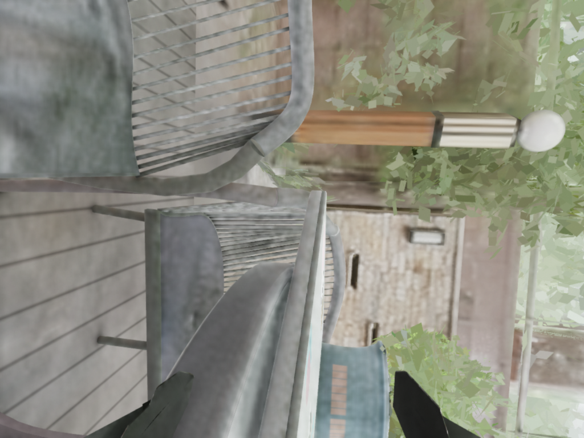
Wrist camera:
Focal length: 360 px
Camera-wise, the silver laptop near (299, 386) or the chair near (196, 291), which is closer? the silver laptop
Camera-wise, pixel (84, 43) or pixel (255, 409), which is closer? pixel (255, 409)
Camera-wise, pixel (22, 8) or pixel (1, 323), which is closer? pixel (22, 8)
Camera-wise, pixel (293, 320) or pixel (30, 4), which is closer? pixel (293, 320)
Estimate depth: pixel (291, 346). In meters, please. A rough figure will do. about 0.22 metres
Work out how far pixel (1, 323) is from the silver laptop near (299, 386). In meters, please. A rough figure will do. about 0.93 metres
